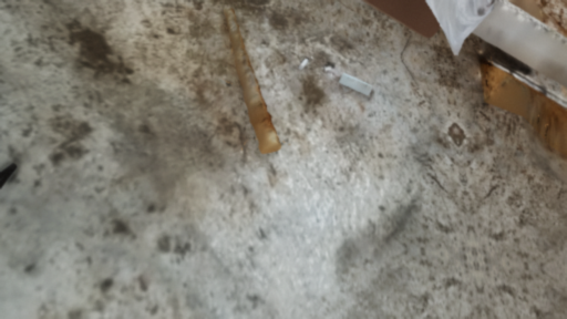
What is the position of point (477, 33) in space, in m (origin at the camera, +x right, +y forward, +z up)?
(0.345, 2.253, 0.223)

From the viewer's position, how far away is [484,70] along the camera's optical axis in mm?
2213

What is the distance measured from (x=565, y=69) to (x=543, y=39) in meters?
0.072

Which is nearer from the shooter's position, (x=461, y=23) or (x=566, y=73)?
(x=461, y=23)

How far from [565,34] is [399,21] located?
35.2 centimetres

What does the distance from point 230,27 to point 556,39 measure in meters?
0.601

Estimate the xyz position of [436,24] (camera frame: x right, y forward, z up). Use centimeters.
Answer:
(26.6, 219.4, 23.3)

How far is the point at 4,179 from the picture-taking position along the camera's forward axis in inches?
67.54

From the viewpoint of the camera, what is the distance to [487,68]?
2.213m

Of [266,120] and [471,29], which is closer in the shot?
[266,120]

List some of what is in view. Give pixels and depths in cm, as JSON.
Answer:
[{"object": "brown stick", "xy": [244, 67], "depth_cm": 198.5}, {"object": "small pale grey block", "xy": [354, 83], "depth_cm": 206.5}]

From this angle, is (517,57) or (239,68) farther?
(517,57)

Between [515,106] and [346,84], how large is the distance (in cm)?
32.7

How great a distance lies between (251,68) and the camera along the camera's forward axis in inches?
78.39

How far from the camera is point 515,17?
222.2cm

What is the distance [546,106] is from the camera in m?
2.196

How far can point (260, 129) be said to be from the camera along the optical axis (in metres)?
1.933

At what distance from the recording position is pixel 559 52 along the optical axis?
7.361 ft
